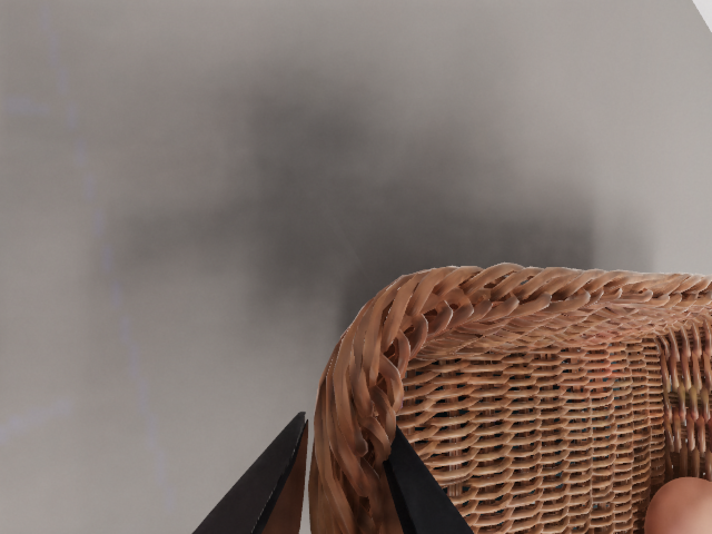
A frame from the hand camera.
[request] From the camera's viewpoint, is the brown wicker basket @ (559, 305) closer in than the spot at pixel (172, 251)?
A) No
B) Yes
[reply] B
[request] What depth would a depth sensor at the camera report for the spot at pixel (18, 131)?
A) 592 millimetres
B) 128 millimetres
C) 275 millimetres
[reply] B
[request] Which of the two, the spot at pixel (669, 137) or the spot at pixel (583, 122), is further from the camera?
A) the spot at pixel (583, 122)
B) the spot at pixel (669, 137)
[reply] B
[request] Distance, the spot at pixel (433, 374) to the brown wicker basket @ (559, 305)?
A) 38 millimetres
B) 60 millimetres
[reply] B
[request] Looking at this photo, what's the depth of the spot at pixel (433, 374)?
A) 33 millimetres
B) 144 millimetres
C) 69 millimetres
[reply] B
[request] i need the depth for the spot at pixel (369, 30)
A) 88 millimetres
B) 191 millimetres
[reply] B
